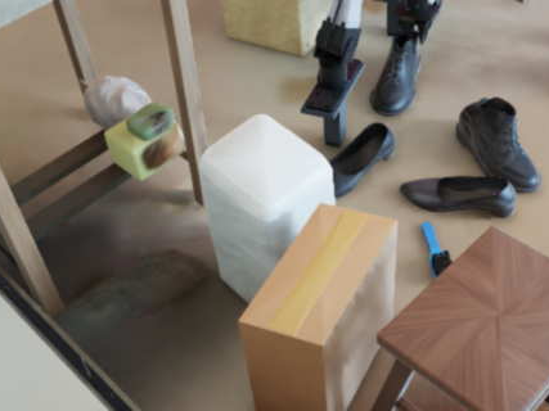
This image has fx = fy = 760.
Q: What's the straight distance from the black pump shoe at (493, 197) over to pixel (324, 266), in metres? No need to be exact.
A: About 0.6 metres.
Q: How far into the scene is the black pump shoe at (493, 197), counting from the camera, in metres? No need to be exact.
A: About 1.6 metres.
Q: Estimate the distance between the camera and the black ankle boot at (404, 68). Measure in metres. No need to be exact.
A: About 2.0 metres.
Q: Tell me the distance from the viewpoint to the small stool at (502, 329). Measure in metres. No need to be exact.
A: About 1.1 metres.
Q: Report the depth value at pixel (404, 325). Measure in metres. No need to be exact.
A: About 1.1 metres.
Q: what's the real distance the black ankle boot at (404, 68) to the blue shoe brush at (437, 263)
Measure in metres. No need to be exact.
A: About 0.6 metres.
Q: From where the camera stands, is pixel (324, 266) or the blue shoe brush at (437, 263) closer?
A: Pixel (324, 266).
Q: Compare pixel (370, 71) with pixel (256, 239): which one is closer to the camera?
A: Pixel (256, 239).
